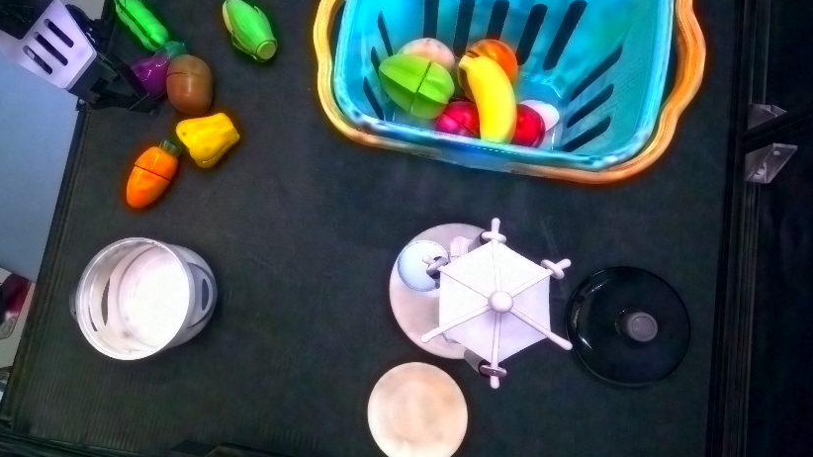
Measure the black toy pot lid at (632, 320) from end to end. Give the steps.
True size ~ 11.5 cm
Opposite edges: (586, 367), (669, 284)
Size in the image = sqrt((669 - 586)**2 + (367 - 284)**2) = 117 px
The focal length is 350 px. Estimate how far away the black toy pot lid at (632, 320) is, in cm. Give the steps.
Distance from the camera = focal length * true size / size in the image = 350 * 11.5 / 117 = 34.4 cm
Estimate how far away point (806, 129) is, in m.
0.29
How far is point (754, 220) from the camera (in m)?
0.33
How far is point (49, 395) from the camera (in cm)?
39.3
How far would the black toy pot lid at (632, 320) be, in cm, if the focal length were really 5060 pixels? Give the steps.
Distance from the camera = focal length * true size / size in the image = 5060 * 11.5 / 117 = 497.4 cm
